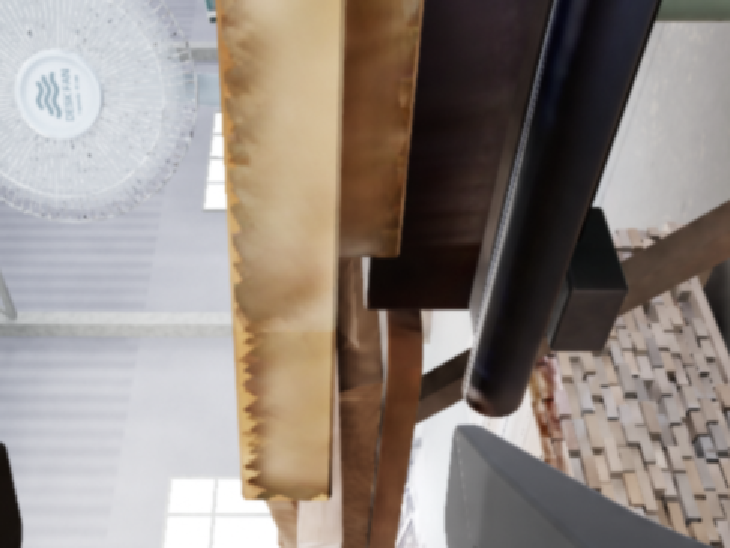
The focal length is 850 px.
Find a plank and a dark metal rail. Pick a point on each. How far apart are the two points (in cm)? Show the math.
Plank: at (283, 350), depth: about 18.1 cm
Dark metal rail: at (576, 131), depth: about 27.4 cm
Difference in the image plane: about 11.8 cm
Depth difference = 27.4 - 18.1 = 9.3 cm
Straight-line distance = sqrt(difference in the image plane^2 + depth difference^2) = sqrt(11.8^2 + 9.3^2) = 15.0 cm
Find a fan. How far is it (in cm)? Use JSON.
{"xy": [96, 56], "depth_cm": 107.3}
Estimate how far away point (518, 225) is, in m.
0.312
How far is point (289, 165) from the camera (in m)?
0.159
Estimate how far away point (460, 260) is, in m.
0.391
